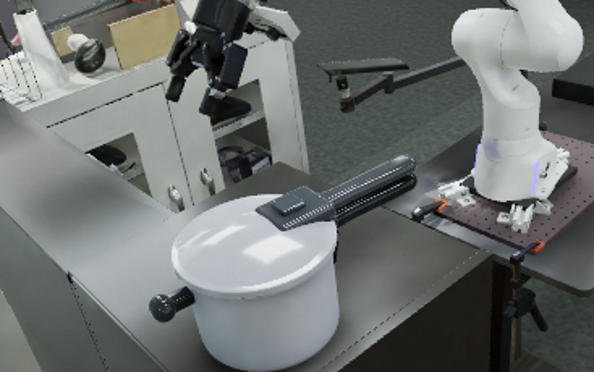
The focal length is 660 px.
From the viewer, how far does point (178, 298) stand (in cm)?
48.2

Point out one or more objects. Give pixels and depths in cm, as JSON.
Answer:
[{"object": "white cylinder", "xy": [55, 73], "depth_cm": 163.5}, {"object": "tan rectangular panel", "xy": [144, 44], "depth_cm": 172.0}]

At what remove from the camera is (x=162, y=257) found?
66.1 cm

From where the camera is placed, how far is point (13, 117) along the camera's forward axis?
1.064 m

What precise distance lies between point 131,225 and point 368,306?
304mm

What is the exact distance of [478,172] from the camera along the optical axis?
1.469 m

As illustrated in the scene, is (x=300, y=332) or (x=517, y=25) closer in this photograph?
(x=300, y=332)

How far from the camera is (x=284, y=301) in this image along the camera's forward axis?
18.44 inches

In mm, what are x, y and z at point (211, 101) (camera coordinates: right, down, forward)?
(-119, -117, 909)

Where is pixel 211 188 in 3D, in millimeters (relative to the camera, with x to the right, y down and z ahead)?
(-255, 8, 1945)

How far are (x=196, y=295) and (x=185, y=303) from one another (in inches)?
0.41

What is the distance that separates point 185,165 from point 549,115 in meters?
1.026

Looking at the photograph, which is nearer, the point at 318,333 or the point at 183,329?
the point at 318,333

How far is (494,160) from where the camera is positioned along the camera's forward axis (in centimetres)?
140.0

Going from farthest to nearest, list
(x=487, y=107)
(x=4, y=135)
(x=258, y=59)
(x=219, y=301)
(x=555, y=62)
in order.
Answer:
(x=258, y=59) → (x=487, y=107) → (x=555, y=62) → (x=4, y=135) → (x=219, y=301)

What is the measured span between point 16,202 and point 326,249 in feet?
1.627

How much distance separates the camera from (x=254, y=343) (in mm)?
484

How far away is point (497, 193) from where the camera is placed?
142.2 centimetres
